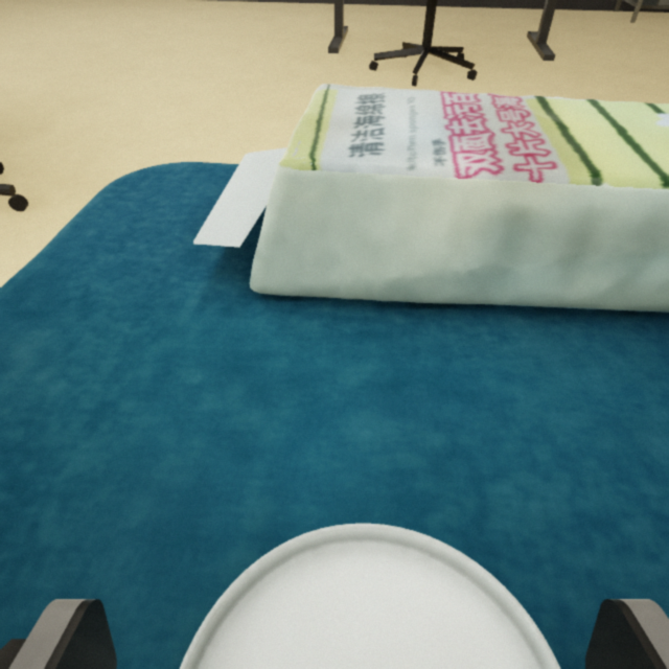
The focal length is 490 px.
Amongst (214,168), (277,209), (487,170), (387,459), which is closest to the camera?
(387,459)

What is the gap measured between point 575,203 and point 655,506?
0.414 ft

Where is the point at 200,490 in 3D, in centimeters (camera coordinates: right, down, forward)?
(-5.0, 5.8, 18.1)

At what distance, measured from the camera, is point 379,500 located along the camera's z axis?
0.18 m

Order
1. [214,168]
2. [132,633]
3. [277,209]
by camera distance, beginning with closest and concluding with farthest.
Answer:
1. [132,633]
2. [277,209]
3. [214,168]

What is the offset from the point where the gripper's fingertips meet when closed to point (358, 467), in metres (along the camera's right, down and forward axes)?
(0.006, 0.001, 0.097)

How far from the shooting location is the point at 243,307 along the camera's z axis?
0.26 metres

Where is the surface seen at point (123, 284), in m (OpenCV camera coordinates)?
(-0.117, -0.027, 0.272)

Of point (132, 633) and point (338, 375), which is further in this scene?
point (338, 375)

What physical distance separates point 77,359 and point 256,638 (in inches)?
7.67

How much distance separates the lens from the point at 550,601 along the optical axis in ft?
0.50

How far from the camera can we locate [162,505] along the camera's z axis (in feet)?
0.58

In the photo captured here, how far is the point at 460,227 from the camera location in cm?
22.8

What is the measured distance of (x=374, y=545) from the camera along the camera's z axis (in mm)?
82

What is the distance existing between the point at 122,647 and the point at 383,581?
0.11 metres

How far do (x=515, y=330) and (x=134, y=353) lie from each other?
18.6cm

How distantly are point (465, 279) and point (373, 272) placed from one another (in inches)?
1.79

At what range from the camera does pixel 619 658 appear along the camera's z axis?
79 millimetres

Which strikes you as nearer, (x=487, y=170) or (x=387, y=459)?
(x=387, y=459)

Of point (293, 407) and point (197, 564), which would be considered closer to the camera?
point (197, 564)

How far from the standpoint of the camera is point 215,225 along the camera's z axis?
0.27 m

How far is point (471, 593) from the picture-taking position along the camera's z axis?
0.08m

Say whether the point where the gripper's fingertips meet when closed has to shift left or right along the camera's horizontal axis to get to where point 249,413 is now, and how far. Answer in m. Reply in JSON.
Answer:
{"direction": "left", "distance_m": 0.039}

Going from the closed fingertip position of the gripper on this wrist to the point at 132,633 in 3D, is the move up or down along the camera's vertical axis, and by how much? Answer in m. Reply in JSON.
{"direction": "down", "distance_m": 0.040}

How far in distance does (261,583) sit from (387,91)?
28.7 centimetres

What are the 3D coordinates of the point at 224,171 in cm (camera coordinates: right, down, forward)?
(-8.4, -12.4, 37.5)

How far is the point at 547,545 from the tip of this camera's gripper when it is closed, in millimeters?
104
